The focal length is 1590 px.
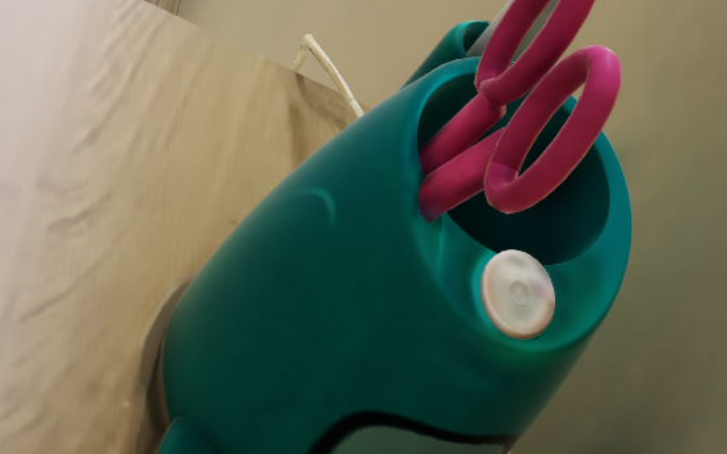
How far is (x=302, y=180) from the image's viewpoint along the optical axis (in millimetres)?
417

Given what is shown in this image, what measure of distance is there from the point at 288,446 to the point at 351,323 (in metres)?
0.04

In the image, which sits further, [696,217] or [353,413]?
[696,217]

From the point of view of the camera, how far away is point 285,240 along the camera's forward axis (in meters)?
0.41

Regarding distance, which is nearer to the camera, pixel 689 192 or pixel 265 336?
pixel 265 336

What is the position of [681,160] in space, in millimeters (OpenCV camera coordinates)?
(96, -20, 484)

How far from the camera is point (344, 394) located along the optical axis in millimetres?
396

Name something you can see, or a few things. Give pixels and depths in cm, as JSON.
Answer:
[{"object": "white power cord", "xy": [356, 106], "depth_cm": 55.2}, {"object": "pink scissors", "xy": [486, 165], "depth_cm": 36.5}, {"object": "teal pen holder", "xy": [375, 341], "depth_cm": 38.7}]

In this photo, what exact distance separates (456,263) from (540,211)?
5.9 cm

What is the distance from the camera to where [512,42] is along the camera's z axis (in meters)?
0.38

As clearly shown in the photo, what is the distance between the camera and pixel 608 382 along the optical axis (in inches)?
18.51

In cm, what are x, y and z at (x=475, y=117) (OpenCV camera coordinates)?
(2.6, -2.6, 37.3)

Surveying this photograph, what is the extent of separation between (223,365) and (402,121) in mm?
85

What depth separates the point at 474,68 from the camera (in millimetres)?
404

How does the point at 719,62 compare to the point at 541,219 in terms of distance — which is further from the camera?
the point at 719,62

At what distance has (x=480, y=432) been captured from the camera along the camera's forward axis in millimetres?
399

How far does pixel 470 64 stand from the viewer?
1.326 ft

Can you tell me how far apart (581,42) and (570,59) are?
9.82 inches
